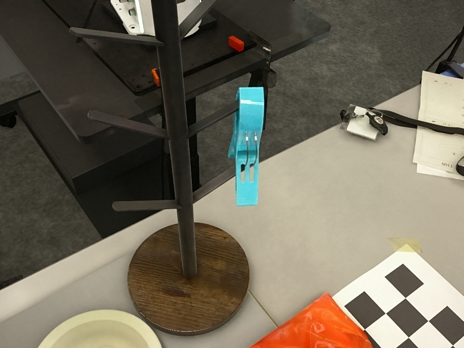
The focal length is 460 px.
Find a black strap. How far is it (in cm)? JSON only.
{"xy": [410, 123], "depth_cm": 87.5}
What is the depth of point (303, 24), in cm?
104.0
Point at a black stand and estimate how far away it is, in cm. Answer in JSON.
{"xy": [176, 287], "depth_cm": 61.9}
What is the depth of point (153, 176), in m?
1.631
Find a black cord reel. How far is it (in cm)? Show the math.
Position in the image: (375, 120)
Opposite edges: (366, 112), (387, 131)
Apparent size = √((387 - 366)² + (131 - 112)²) = 28 px
Actual size ≈ 5.3 cm
Distance = focal length · actual size / apparent size = 460 · 5.3 / 28 = 87.1 cm
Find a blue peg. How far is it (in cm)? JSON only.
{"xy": [253, 105], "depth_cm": 41.1}
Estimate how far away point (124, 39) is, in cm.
33.1
